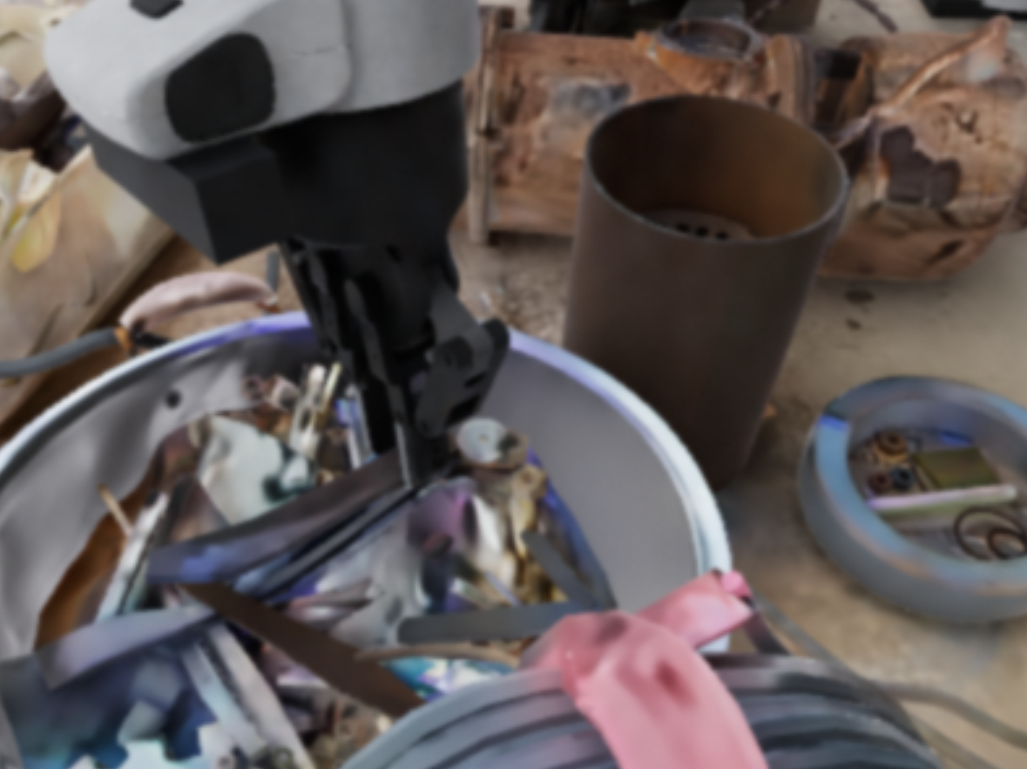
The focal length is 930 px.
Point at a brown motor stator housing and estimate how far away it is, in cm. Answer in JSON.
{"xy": [696, 255], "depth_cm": 42.1}
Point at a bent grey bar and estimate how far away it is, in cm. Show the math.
Location: (275, 542)
Opposite edges: (149, 583), (402, 477)
Apparent size = √((402 - 149)² + (583 - 477)²) = 274 px
Physical size ≈ 11.5 cm
Depth = focal length × physical size / apparent size = 930 × 11.5 / 274 = 39.0 cm
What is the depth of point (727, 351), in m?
0.467
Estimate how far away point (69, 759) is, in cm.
37.8
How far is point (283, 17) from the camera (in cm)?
24.9
